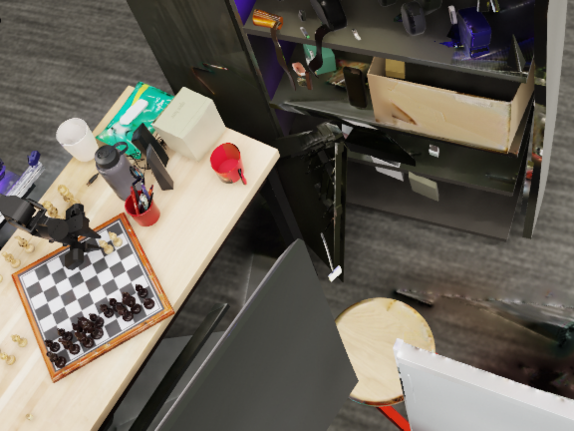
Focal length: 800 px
What distance separates the white cup @ (78, 139) from the camera in m? Number only.
2.56

Give me the depth of the red mug @ (227, 162). Measure in m. Number only.
2.44

Could you estimate how far the red cup @ (144, 220) is from the camera in m? Number only.
2.36

Find the distance between pixel (248, 177) and the camera. Measure in m. Number only.
2.41

Looking at this photo, what's the depth of pixel (135, 119) in m? Number only.
2.55

Measure the straight-line distance from the white cup @ (78, 139) to pixel (135, 119). Measure in m. Number only.
0.19

Checking: how far is pixel (123, 347) from my camera right now in m? Number only.
2.23

